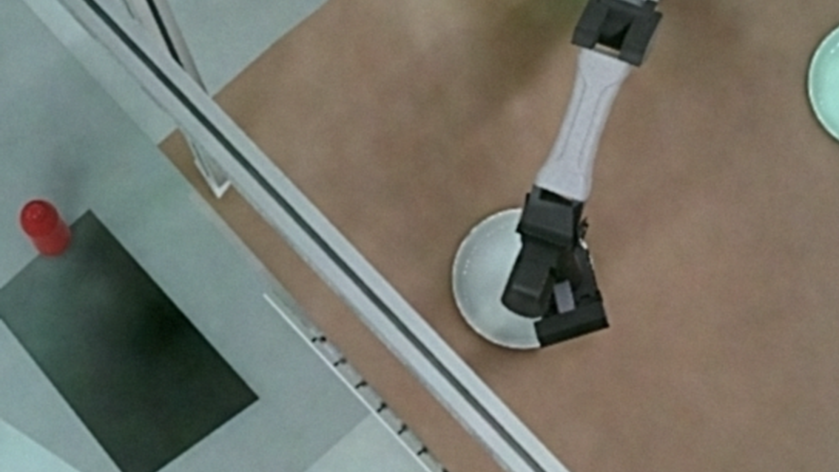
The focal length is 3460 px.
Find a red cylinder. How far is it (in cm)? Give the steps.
Position in the image: (50, 230)
Opposite edges: (27, 238), (61, 216)
Apparent size = √((61 - 27)² + (238 - 216)²) = 40 px
Real size ≈ 6.0 cm
Depth = focal length · real size / apparent size = 3460 · 6.0 / 40 = 519.0 cm
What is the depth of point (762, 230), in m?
4.556
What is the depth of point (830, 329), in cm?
452.9
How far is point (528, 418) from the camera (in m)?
4.514
